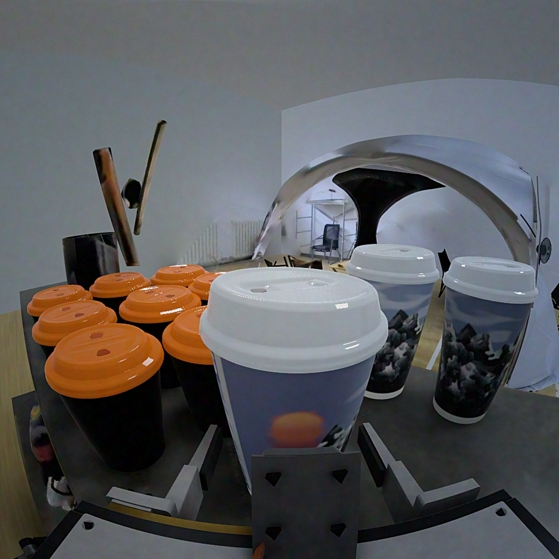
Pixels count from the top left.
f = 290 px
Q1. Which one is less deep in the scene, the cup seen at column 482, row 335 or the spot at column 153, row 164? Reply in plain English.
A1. Looks like the cup seen at column 482, row 335.

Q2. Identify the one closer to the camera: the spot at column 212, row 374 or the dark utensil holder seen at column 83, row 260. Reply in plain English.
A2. The spot at column 212, row 374 is nearer.

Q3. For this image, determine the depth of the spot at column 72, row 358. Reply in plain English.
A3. Somewhere near 140 mm.

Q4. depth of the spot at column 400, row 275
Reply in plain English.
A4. Depth: 217 mm.

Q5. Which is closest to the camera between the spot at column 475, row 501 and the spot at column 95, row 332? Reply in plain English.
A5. Going with the spot at column 475, row 501.

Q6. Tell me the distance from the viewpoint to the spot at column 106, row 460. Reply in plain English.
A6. Somewhere near 155 mm.

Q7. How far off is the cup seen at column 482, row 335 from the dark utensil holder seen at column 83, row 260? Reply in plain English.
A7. About 608 mm apart.

